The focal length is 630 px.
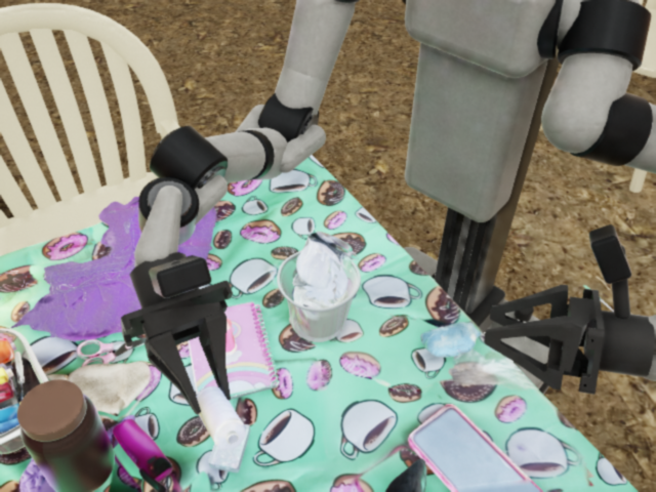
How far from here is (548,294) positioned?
0.64m

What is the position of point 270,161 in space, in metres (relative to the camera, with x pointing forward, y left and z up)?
(0.813, 0.074, 0.108)

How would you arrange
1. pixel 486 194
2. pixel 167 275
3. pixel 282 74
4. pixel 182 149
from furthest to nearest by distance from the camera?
pixel 486 194 → pixel 282 74 → pixel 182 149 → pixel 167 275

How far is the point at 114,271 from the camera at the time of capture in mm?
978

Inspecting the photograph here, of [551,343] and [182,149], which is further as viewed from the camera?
[182,149]

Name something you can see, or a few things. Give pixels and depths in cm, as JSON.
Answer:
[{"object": "clear round plastic tub", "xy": [311, 326], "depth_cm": 85.7}, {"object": "white thread spool", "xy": [214, 408], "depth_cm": 55.8}, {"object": "dark brown jar", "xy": [79, 455], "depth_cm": 67.5}]

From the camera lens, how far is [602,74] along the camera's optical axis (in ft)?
2.40

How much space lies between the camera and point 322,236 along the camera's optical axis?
0.85 m

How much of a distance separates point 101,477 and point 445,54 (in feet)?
2.29

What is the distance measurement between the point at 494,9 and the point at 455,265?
62.6 centimetres

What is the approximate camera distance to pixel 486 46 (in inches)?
31.55

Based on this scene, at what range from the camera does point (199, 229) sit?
3.427 ft

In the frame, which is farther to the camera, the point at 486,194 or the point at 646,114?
the point at 486,194

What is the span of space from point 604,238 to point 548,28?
32.0 cm

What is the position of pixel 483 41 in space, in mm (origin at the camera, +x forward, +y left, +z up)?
(800, -196, 258)

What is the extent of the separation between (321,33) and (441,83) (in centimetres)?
19.3

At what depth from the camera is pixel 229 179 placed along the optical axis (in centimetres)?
72.9

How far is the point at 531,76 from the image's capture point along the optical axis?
0.85m
